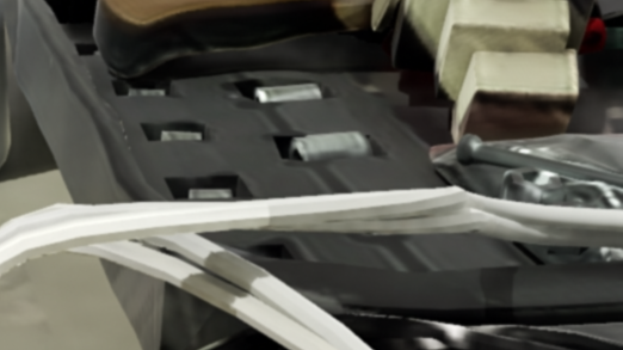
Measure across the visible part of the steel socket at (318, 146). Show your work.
Physical span ~ 1.8 cm
Edges: (289, 149), (369, 143)
Span in pixels = sqrt((369 - 289)**2 + (149 - 143)**2) = 80 px
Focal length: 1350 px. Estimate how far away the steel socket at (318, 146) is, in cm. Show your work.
Distance from the camera = focal length * physical span / span in pixels = 1350 * 1.8 / 80 = 30.4 cm
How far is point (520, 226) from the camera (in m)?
0.17
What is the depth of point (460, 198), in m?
0.15
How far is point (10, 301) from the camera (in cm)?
24.6
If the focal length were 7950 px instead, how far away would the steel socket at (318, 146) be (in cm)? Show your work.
Distance from the camera = focal length * physical span / span in pixels = 7950 * 1.8 / 80 = 178.9 cm
